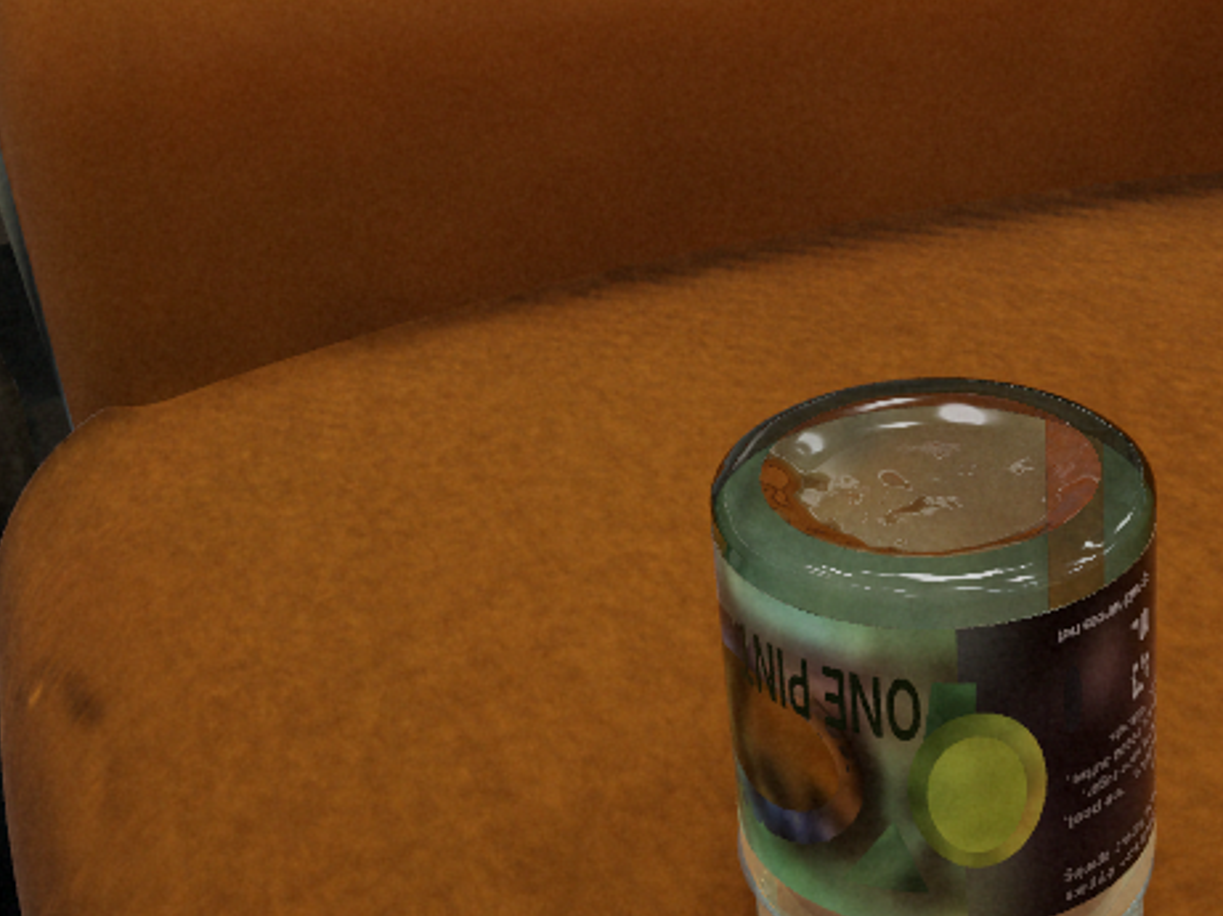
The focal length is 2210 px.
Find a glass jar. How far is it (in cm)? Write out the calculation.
Location: (943, 686)
Edge pixels: (727, 706), (1156, 706)
Size in the image = 1156 - 727 = 429 px
Real size ≈ 8.1 cm
Depth = focal length × real size / size in the image = 2210 × 8.1 / 429 = 41.7 cm
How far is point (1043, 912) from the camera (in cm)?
41.5
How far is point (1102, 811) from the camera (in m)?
0.413
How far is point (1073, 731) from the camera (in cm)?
40.1
